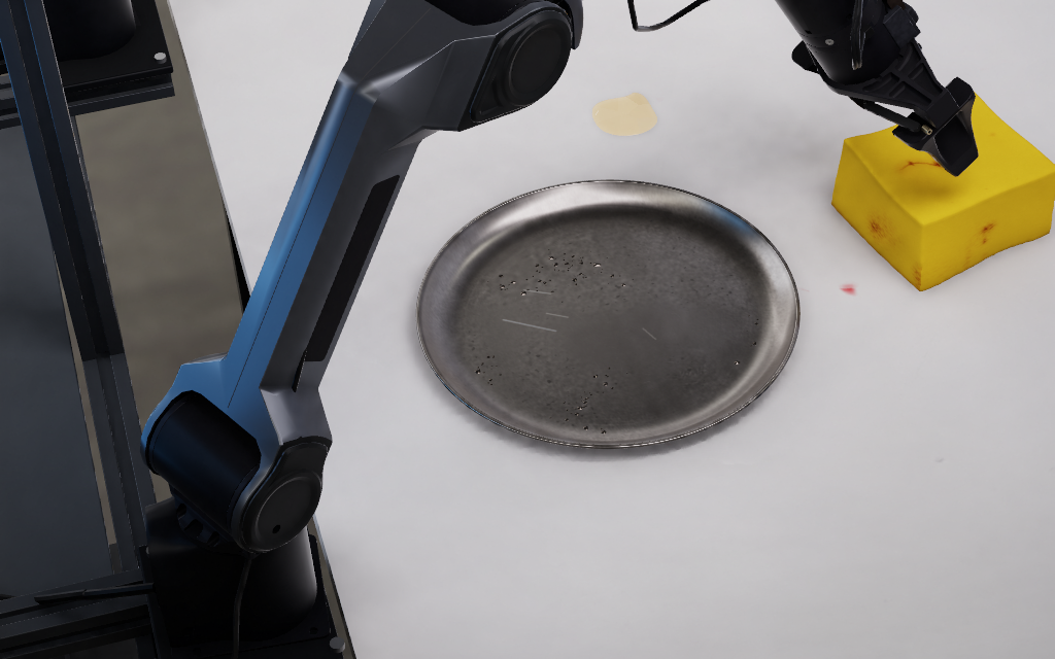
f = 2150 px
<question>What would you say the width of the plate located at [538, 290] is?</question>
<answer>Around 27 cm.</answer>
